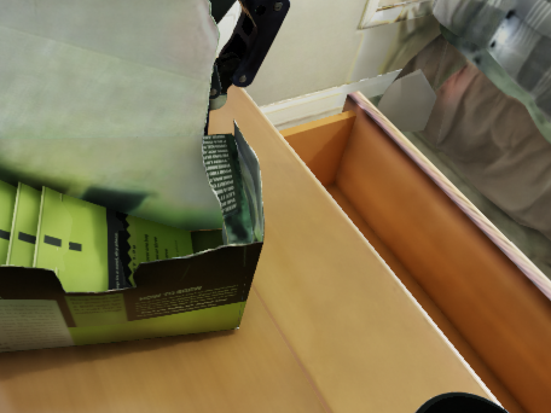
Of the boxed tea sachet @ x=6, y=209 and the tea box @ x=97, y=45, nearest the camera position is the tea box.
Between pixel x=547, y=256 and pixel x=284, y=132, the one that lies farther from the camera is pixel x=547, y=256.
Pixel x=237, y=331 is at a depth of 10.9 inches.
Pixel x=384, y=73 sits 74.8 inches from the camera.
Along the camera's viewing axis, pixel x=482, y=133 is 62.2 inches out.
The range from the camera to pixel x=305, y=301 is 11.6 inches.
